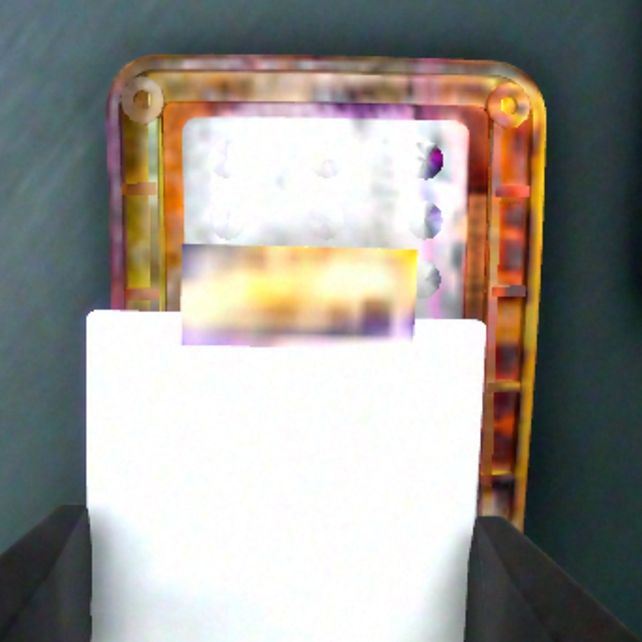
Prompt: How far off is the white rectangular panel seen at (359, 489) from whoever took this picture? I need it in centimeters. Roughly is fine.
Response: Around 12 centimeters

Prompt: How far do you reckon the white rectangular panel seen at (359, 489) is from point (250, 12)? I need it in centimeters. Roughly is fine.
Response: Around 7 centimeters

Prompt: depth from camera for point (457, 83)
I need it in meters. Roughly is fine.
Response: Around 0.14 meters

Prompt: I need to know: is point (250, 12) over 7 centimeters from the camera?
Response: Yes

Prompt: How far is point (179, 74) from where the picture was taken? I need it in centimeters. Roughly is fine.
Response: Around 14 centimeters

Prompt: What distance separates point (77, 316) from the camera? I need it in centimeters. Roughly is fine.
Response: Around 15 centimeters

